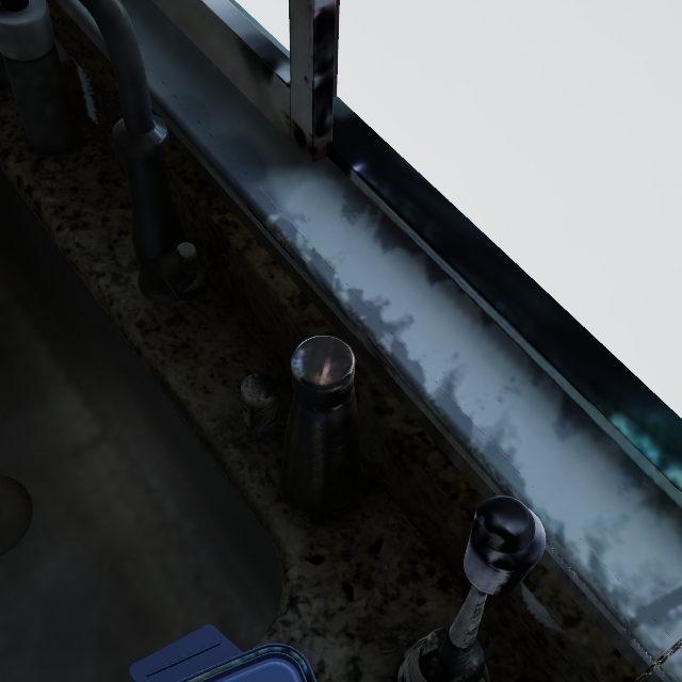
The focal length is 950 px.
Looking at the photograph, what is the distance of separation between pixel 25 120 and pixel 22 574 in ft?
1.683

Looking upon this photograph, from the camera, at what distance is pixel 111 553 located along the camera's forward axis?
3.530 ft

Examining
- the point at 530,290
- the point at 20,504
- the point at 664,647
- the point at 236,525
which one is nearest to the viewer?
the point at 664,647

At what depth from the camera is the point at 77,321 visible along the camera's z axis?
1.150m

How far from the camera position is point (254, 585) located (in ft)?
3.233

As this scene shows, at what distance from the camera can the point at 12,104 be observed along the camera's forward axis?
3.812 feet

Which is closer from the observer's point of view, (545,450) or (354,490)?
(545,450)

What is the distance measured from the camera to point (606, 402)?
67.0cm

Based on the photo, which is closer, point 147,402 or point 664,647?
point 664,647

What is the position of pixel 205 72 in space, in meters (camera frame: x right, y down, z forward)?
(-0.128, -0.253, 0.896)

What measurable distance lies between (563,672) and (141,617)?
49.8 centimetres

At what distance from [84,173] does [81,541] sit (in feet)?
1.390

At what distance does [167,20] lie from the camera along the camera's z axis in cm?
94.1

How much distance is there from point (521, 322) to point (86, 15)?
1.798 feet

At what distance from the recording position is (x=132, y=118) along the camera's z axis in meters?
0.800

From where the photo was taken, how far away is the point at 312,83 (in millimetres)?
757

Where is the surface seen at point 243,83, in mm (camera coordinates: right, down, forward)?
(-89, -235, 866)
